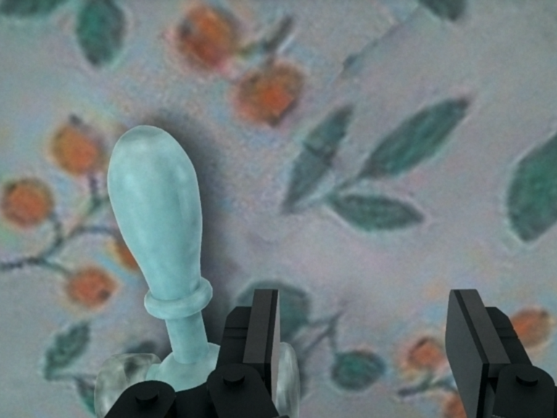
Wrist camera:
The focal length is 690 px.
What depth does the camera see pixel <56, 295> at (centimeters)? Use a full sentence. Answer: From the viewpoint of this photo, pixel <56, 295> is 28.8 centimeters away.
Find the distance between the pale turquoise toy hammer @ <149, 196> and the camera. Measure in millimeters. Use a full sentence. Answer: Looking through the camera, the pale turquoise toy hammer @ <149, 196> is about 235 millimeters away.
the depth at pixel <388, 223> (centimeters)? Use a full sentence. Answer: The range from the camera to pixel <388, 223> is 27.0 centimeters.
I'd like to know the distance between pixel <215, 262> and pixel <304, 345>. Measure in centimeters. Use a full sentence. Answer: Measured in 3D, the distance from pixel <215, 262> to pixel <304, 345> is 5.4 centimeters.
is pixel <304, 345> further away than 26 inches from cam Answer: No
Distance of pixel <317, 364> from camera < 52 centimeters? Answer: Yes
